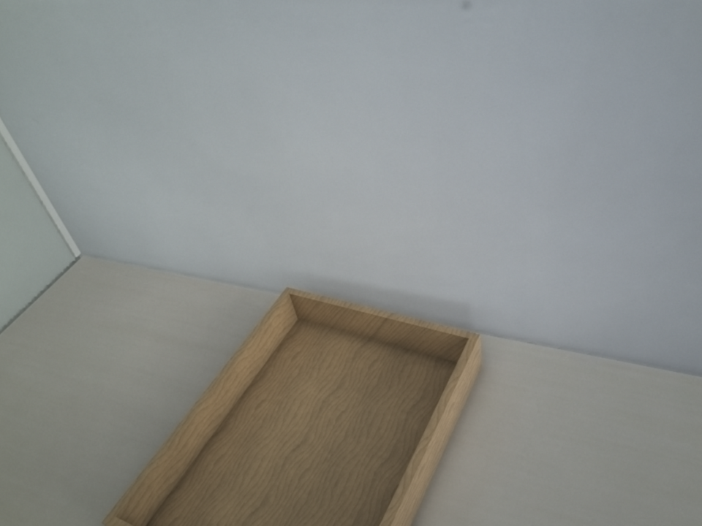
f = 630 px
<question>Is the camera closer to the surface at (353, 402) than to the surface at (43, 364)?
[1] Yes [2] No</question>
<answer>1</answer>
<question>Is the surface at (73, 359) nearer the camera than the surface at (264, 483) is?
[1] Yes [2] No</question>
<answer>2</answer>
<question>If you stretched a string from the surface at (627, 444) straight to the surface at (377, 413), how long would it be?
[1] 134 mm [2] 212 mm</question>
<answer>2</answer>
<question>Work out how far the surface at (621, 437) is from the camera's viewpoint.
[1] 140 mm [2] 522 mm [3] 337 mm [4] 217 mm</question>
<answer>2</answer>
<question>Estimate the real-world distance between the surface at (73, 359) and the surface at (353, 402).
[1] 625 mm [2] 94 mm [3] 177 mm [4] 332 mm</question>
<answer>4</answer>
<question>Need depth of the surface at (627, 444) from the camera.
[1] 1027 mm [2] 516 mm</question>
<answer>2</answer>
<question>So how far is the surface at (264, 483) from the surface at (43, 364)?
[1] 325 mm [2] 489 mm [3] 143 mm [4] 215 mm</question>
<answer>1</answer>
